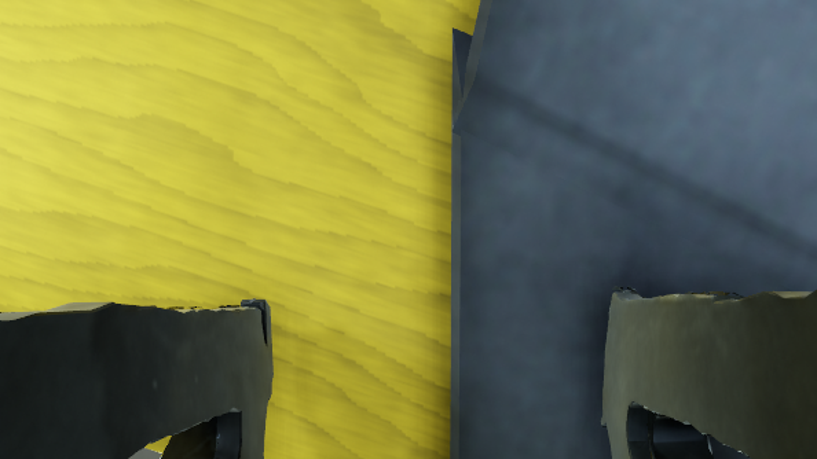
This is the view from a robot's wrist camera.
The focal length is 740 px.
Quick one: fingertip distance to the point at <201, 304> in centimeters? around 3.3 cm
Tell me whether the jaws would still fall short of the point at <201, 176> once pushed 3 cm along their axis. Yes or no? no
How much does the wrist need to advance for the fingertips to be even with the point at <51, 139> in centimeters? around 1.7 cm
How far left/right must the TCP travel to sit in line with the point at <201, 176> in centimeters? left by 2.9 cm
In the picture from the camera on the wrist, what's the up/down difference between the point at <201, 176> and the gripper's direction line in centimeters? up by 1.7 cm
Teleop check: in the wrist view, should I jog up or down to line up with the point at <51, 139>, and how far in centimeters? up by 2.1 cm
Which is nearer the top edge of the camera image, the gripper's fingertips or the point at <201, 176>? the point at <201, 176>
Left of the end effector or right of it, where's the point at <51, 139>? left
